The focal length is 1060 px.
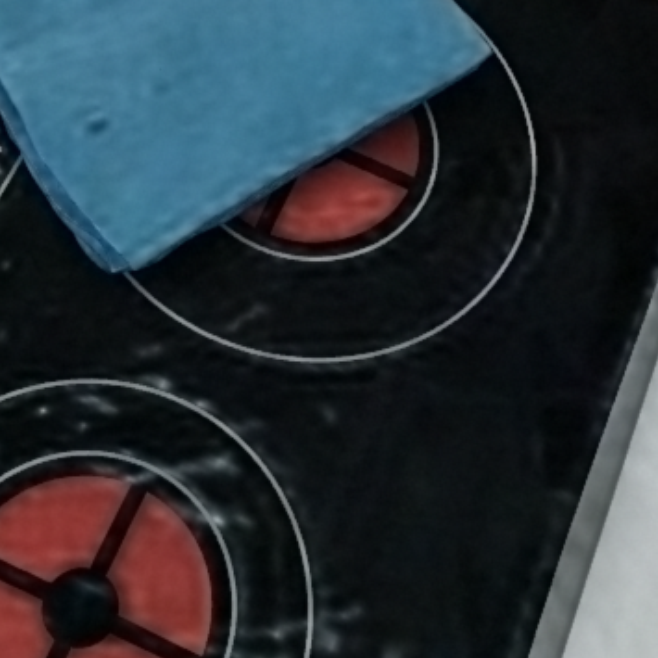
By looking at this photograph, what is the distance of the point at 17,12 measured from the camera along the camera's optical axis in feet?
0.77

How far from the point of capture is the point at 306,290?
0.772 ft

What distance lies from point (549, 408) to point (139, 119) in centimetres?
11.0

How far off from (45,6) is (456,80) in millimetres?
98

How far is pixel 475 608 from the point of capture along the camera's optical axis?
0.727 feet

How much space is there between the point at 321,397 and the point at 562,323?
0.188 feet

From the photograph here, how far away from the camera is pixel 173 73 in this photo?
9.29 inches

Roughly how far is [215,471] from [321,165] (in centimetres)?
7.4

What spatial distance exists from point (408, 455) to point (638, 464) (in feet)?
0.17

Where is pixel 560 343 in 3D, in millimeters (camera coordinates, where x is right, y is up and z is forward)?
(51, -3, 240)

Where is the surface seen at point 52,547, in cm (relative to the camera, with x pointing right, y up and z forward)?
(-5.5, -4.3, 21.3)

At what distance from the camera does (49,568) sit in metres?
0.21

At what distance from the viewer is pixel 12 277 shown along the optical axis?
0.23 metres

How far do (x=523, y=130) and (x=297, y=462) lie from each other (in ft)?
0.32

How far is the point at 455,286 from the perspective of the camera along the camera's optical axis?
240mm

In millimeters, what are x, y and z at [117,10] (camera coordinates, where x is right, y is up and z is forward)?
(-49, 74, 239)

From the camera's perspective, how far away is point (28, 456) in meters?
0.22

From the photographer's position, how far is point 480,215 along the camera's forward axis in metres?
0.25
